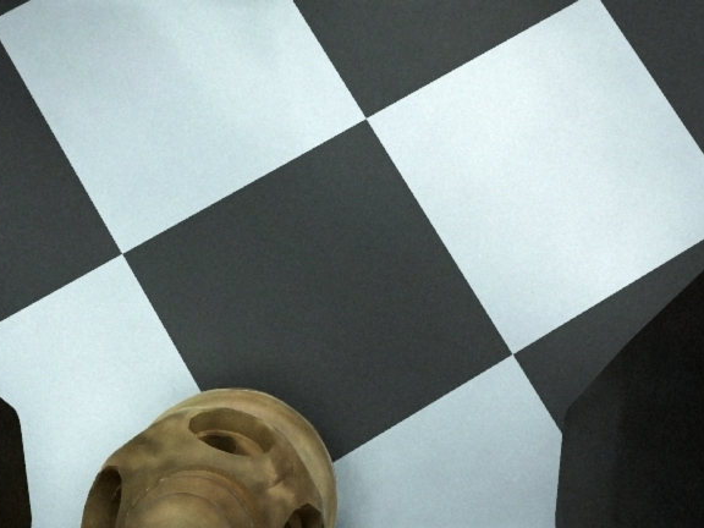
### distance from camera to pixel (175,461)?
About 7.7 centimetres.

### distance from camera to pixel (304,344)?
About 13.0 centimetres.

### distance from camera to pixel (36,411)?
About 12.6 centimetres.

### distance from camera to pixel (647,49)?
About 14.0 centimetres.

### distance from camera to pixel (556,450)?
About 13.0 centimetres.

